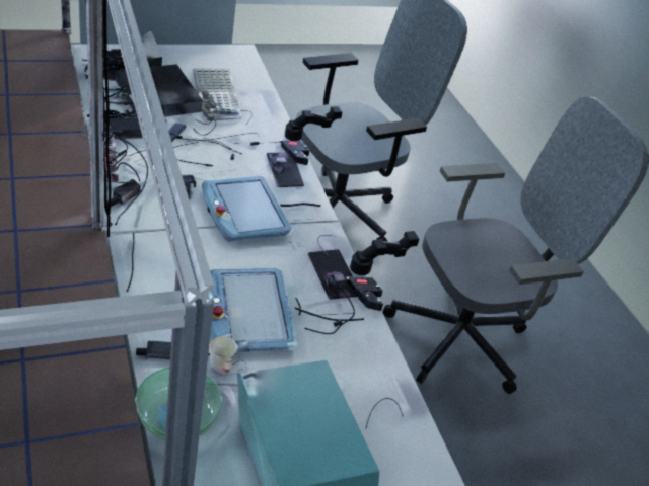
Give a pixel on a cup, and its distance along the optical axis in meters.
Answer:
[222, 357], 2.068 meters

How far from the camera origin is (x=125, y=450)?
172.9 centimetres

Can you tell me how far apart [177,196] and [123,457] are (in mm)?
971

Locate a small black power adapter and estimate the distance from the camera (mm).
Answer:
(157, 352), 2021 mm

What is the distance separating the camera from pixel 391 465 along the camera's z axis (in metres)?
1.915

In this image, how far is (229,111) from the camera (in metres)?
2.968

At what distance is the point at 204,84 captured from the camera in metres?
3.088

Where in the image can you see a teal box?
(329, 442)

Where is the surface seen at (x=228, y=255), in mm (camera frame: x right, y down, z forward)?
(-295, 39, 2388)

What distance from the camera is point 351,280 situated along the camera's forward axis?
2.358 metres

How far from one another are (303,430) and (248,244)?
0.821 meters

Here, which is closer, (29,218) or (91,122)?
(91,122)

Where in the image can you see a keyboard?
[225,101]

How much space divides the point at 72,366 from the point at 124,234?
60.0 cm

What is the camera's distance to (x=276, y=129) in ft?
9.749

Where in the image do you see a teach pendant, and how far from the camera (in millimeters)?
(259, 217), 2501 millimeters

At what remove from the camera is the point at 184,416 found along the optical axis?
38.28 inches

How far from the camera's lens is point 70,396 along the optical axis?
5.938 feet

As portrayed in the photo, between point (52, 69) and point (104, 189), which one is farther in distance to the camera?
point (52, 69)

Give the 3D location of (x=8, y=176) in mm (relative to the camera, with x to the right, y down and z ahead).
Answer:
(-964, -203, 2365)

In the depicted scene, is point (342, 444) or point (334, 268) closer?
point (342, 444)

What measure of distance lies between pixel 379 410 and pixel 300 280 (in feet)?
1.661
